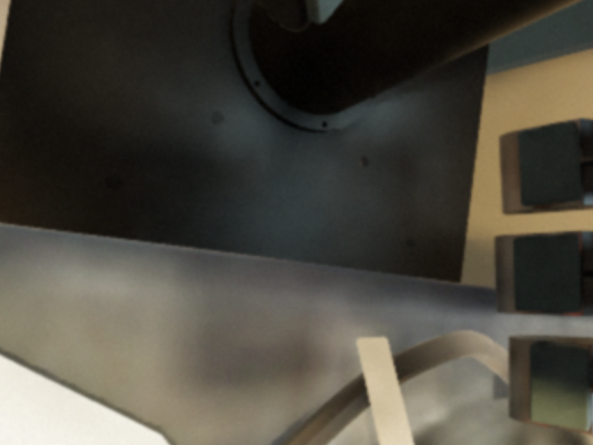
Query: I'd like to know which is nearer the camera: the surface at (505,295) or the surface at (290,232).
Result: the surface at (505,295)
Query: Depth-wise, which is further back, the surface at (20,377) or the surface at (397,2)?
Result: the surface at (397,2)
Query: What distance is the surface at (13,394) from the camera at?
Result: 94 millimeters
Query: Measure how far the surface at (397,412) and the surface at (52,438) are from each other.
Result: 71 millimeters
Query: For the log: distance between the surface at (505,295) and the surface at (397,2)?
Result: 270 millimeters
